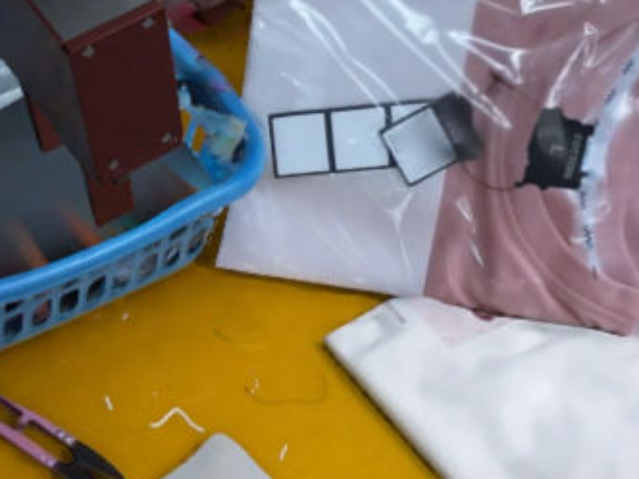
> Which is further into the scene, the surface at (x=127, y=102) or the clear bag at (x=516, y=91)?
Probably the clear bag at (x=516, y=91).
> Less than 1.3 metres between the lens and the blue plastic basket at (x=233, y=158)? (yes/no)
yes
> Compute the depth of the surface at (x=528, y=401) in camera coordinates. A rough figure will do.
0.82 metres, roughly.
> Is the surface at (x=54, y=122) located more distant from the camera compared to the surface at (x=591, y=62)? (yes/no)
no
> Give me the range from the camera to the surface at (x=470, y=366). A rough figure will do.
Depth: 0.83 metres.
